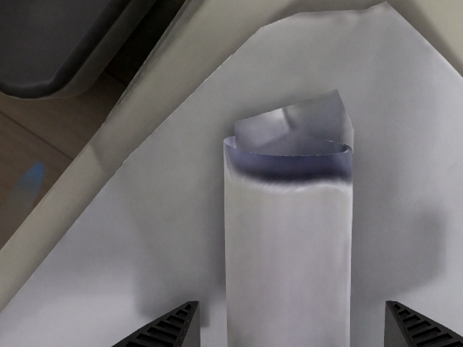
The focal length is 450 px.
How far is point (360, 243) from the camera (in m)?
0.207
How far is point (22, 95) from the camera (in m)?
0.614
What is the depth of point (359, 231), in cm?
20.6
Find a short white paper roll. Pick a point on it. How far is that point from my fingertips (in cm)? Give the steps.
Where the fingertips would meet: at (291, 321), depth ≈ 18.7 cm
Short white paper roll: at (265, 333), depth ≈ 15.5 cm
Forward = object depth − fingertip depth = 15.5 − 18.7 = -3.2 cm
Right of the fingertips ≈ -1.0 cm
Down from the fingertips ≈ -0.7 cm
Distance = √(forward² + right² + down²) = √((-3.2)² + (-1.0)² + (-0.7)²) = 3.4 cm
